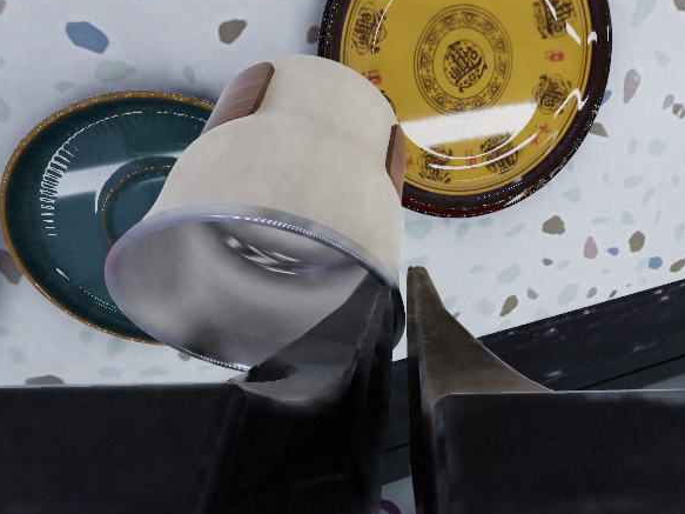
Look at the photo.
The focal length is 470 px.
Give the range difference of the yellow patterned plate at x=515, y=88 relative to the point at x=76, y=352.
-6.6 centimeters

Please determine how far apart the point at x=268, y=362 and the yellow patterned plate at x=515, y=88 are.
23.2 centimeters

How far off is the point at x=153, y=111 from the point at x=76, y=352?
15.6 centimeters

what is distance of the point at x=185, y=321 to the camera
16.2 centimeters

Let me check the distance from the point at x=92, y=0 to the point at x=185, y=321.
16.0 centimeters

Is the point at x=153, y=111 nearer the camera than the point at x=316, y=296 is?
No

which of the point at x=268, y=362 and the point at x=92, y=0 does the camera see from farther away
The point at x=92, y=0

